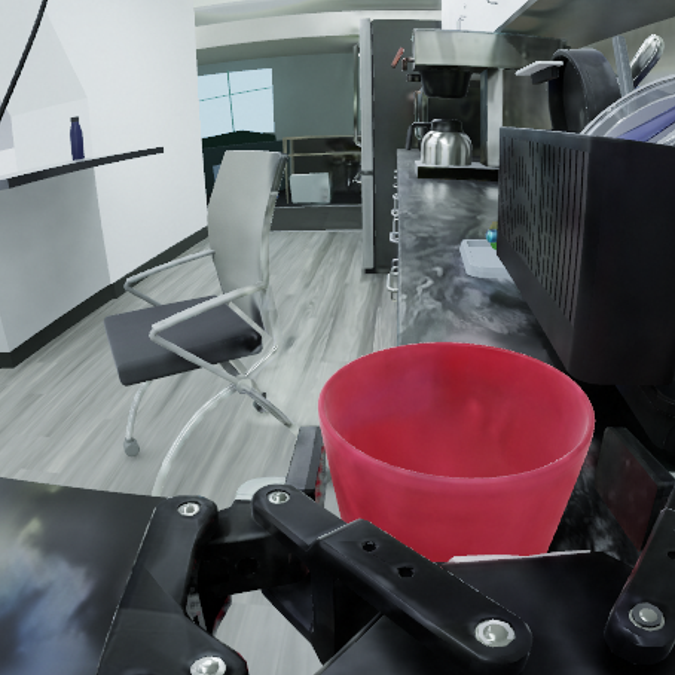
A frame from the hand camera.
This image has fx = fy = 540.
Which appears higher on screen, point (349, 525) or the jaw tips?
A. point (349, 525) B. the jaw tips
B
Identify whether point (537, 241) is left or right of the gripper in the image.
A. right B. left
A
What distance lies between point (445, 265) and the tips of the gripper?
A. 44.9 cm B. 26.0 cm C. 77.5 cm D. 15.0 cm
A
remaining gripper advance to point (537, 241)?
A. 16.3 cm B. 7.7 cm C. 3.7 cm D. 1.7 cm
A
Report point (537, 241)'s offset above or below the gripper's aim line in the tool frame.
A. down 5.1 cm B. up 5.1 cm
B
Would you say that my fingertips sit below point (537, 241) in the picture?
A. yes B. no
A
